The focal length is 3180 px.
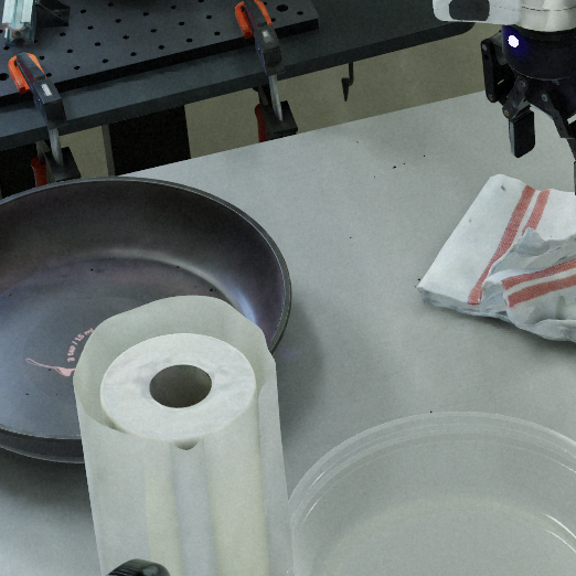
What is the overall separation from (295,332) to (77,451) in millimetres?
236

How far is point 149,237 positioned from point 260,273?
117 millimetres

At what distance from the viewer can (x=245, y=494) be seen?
2.160m

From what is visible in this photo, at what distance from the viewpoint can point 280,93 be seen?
14.033 feet

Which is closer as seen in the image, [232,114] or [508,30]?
[508,30]

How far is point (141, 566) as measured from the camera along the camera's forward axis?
78.38 inches

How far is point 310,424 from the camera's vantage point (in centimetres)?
250.0

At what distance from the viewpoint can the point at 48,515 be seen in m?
2.442

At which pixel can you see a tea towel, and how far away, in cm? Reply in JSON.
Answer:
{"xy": [556, 235], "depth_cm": 260.1}

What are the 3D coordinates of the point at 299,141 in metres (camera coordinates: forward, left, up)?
(2.759, -0.010, 0.127)

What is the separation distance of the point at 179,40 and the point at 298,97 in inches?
58.51

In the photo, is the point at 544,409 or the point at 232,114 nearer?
the point at 544,409

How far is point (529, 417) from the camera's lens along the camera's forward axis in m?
2.491

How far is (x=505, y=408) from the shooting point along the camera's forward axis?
2.500 m

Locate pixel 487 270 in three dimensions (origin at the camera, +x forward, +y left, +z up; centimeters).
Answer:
(260.8, -16.3, 1.4)

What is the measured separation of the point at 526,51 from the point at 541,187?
1.025ft

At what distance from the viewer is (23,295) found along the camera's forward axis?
2.628 metres

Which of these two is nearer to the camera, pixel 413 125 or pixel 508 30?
pixel 508 30
